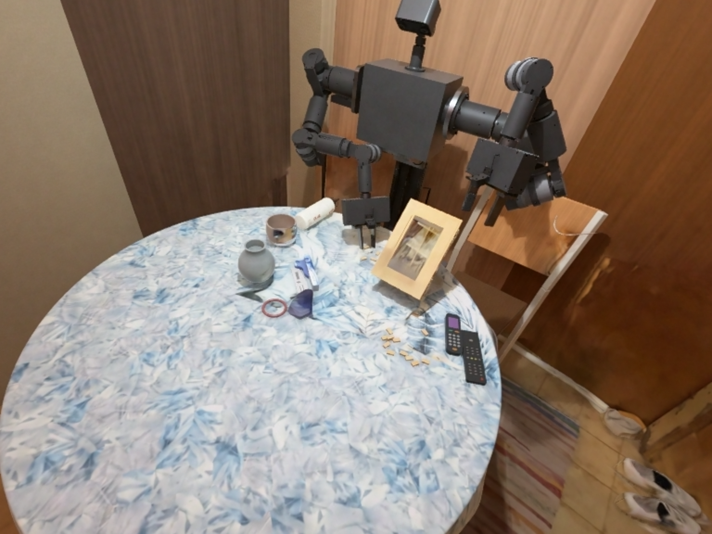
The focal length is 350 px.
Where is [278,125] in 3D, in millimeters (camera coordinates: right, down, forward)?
(-406, -742, 1810)

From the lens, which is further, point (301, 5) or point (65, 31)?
point (301, 5)

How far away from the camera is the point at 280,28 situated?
1553 mm

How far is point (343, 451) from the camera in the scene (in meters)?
0.688

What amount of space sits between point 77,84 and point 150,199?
47.8 cm

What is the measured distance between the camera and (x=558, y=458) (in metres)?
1.464

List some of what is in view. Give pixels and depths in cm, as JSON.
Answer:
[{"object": "large black remote", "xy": [476, 363], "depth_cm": 87.4}, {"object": "white sneaker", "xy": [650, 507], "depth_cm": 132.8}, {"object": "pinkish-brown pot", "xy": [281, 227], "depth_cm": 120.9}, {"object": "grey vase", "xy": [257, 271], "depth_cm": 95.7}, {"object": "white glue bottle", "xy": [309, 219], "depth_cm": 122.2}, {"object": "small black remote", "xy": [454, 326], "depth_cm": 95.6}]

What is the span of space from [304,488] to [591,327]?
154.0cm

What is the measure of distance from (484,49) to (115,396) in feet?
5.409

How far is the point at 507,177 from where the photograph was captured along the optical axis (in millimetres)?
728

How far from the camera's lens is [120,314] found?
87.7 cm

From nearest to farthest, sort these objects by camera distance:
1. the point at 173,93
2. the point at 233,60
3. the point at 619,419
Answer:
1. the point at 173,93
2. the point at 233,60
3. the point at 619,419

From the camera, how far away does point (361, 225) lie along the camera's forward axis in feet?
3.774

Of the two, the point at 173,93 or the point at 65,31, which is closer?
the point at 65,31

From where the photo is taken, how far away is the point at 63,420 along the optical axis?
67.3 cm

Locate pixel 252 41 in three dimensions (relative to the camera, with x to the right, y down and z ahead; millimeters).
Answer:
(-445, -973, 1487)

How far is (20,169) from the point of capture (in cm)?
110.0

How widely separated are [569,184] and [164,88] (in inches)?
65.96
